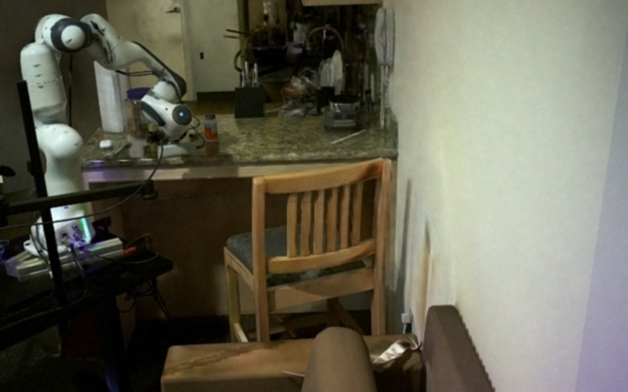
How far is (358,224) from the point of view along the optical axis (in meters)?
2.415

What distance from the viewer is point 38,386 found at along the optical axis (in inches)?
115.90

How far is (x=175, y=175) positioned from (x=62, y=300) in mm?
739

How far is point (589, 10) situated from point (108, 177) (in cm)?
203.1

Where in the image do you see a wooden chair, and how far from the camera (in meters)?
[335,271], 2.537 meters

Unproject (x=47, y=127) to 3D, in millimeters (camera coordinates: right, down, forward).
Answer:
(-814, -209, 2190)

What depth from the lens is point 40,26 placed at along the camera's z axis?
213.1 centimetres

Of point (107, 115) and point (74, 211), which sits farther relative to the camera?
point (107, 115)

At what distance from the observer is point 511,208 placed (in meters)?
1.363

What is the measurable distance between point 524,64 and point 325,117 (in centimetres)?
163.8

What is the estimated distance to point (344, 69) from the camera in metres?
3.901

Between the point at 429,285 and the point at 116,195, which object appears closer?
the point at 116,195

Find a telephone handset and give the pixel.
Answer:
(377, 29)

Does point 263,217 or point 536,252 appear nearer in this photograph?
point 536,252

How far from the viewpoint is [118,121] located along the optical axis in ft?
9.548

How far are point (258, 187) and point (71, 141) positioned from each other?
57.4cm

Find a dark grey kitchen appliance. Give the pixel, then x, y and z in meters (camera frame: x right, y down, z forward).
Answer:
[347, 108], at (0.135, -0.350, 2.852)

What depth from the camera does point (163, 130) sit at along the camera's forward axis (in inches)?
96.88

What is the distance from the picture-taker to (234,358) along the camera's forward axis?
1.929 metres

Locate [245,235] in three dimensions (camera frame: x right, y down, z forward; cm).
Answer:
(-26.4, 15.3, 277.2)
